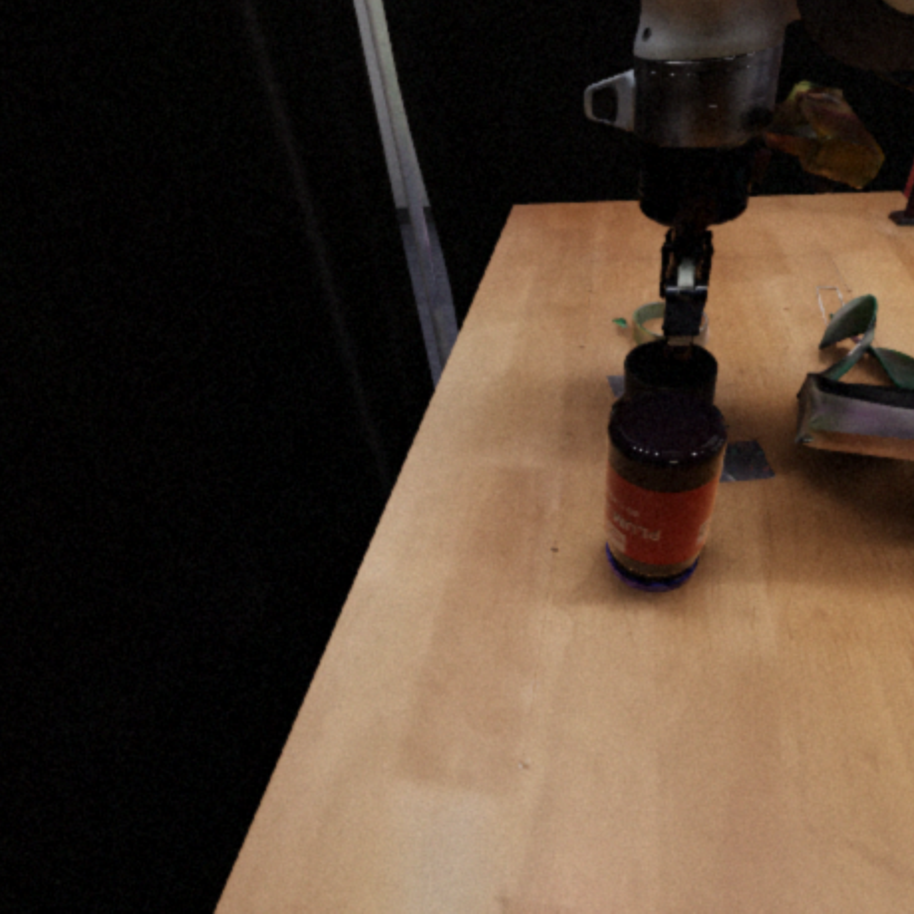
To pick up the plum jam jar at pixel x=668, y=497, how wide is it across? Use mm. Reply in plain English.
=> From the image, the width of the plum jam jar at pixel x=668, y=497 is estimated at 69 mm.
